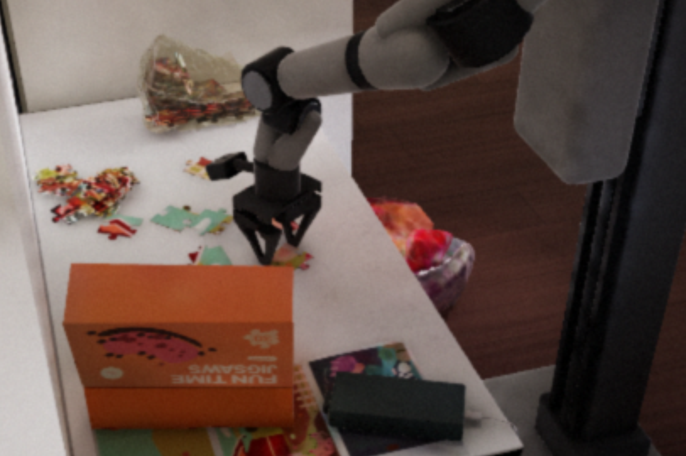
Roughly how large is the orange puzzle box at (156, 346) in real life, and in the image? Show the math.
True size ≈ 21.8 cm
Edge pixels: (69, 346), (294, 346)
Size in pixels = 294 - 69 = 225 px
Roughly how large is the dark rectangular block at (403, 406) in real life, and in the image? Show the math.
True size ≈ 14.7 cm
Edge pixels: (324, 397), (464, 413)
Size in pixels = √((464 - 324)² + (413 - 397)²) = 141 px
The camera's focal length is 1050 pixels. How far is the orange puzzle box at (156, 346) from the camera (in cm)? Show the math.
Distance from the camera = focal length · true size / size in pixels = 1050 · 21.8 / 225 = 101.7 cm
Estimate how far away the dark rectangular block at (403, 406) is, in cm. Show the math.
Distance from the camera = focal length · true size / size in pixels = 1050 · 14.7 / 141 = 109.5 cm
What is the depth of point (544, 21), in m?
1.33
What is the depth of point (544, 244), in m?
2.64
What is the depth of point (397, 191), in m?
2.86
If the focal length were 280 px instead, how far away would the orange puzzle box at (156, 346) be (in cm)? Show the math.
Distance from the camera = focal length · true size / size in pixels = 280 · 21.8 / 225 = 27.1 cm
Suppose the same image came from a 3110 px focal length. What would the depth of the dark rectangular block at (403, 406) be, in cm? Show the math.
Distance from the camera = focal length · true size / size in pixels = 3110 · 14.7 / 141 = 324.2 cm
